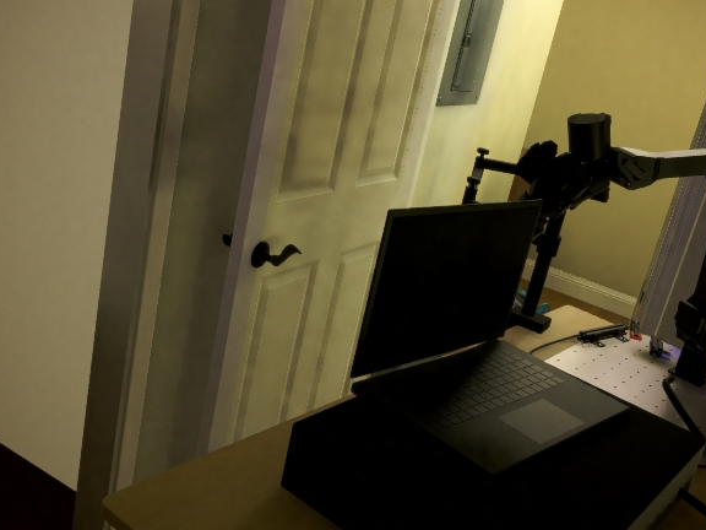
Q1. what depth is the surface at (146, 241) at
A rough figure will do.
A1. 1.8 m

Q2. camera to the surface at (292, 75) distance pls
A rough figure will do.
A2. 1.8 m

Q3. Which is farther out, the laptop at (432, 254) or the surface at (258, 93)?
A3. The surface at (258, 93)

Q4. Roughly how much farther back than the surface at (325, 515) is the surface at (141, 142)? A rough figure will do.
A4. 0.8 m

Q5. Roughly how far is the surface at (258, 93) from the laptop at (432, 254) in the actual scene? A rough figure will do.
A5. 0.9 m

Q6. i need the depth for the surface at (298, 470)
A rough figure will do.
A6. 0.9 m

